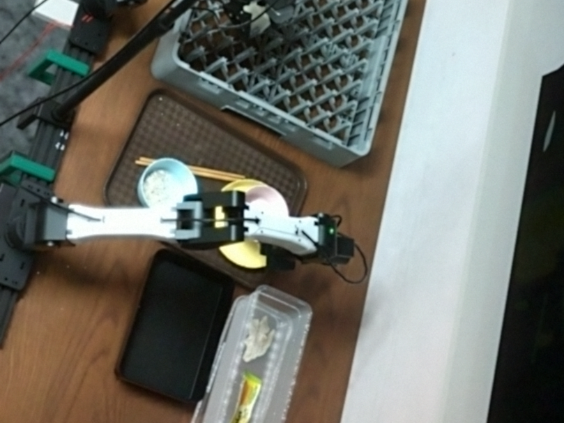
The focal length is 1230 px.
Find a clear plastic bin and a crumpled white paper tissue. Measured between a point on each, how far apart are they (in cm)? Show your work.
Clear plastic bin: at (296, 320), depth ≈ 252.8 cm
Crumpled white paper tissue: at (256, 331), depth ≈ 250.8 cm
Difference in the image plane ≈ 8.2 cm
Depth difference = 252.8 - 250.8 = 2.0 cm
Straight-line distance = √(difference in the image plane² + depth difference²) = √(8.2² + 2.0²) = 8.4 cm
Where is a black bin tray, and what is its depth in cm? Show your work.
Position in the image: (178, 369)
Edges: (156, 391), (197, 261)
Size in pixels = √((197 - 156)² + (391 - 261)²) = 136 px
True size ≈ 26.5 cm
Distance from the camera = focal length · true size / size in pixels = 1230 · 26.5 / 136 = 239.7 cm
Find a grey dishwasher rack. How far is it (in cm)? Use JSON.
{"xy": [305, 137], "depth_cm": 265.0}
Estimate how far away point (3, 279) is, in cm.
224.7
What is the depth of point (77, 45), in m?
2.439
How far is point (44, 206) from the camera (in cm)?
219.5
